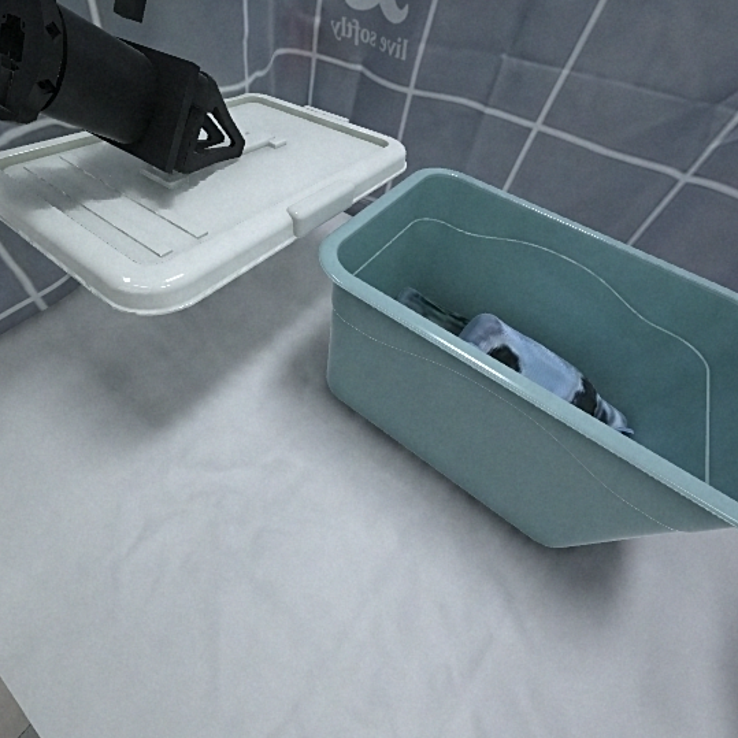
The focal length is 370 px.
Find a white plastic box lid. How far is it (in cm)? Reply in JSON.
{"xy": [154, 253], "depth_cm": 23.1}
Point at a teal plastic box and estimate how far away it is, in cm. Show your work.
Pixel: (655, 322)
Opposite edges: (514, 525), (635, 249)
Span in pixels = √((635 - 514)² + (525 - 249)²) = 301 px
Actual span ≈ 25.8 cm
Depth = focal length × actual span / span in pixels = 370 × 25.8 / 301 = 31.7 cm
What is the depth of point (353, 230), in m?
0.29
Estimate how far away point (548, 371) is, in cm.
35.4
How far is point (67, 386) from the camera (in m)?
0.37
